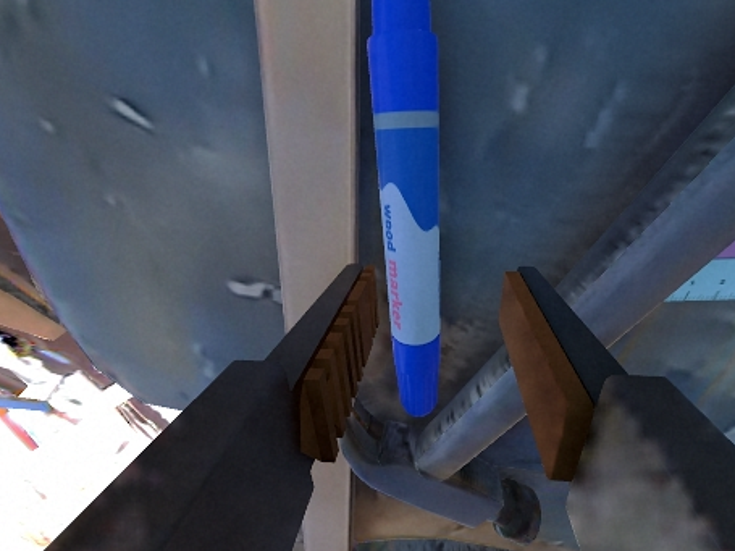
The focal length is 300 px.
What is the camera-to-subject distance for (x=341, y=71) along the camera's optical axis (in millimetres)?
87

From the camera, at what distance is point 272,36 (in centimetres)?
8.8

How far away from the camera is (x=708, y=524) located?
17 millimetres

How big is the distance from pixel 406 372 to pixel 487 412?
0.111 ft

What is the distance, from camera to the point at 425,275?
98mm

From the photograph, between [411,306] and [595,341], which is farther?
[411,306]

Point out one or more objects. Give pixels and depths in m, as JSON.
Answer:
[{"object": "blue marker", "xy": [403, 104], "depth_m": 0.078}]

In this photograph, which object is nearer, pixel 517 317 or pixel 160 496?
pixel 160 496

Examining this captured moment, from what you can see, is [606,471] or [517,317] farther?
[517,317]

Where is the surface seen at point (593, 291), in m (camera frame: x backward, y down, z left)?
(-0.080, 0.005, -0.068)

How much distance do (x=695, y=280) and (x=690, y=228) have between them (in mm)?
47

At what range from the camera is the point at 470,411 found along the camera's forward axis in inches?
4.42

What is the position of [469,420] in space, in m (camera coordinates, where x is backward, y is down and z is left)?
(-0.113, 0.056, -0.042)

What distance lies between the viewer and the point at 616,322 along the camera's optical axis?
0.080m

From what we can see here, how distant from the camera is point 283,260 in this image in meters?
0.118

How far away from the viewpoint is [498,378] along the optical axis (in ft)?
0.339

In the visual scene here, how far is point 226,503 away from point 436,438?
0.381 feet

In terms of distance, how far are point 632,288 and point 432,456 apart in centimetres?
10.1
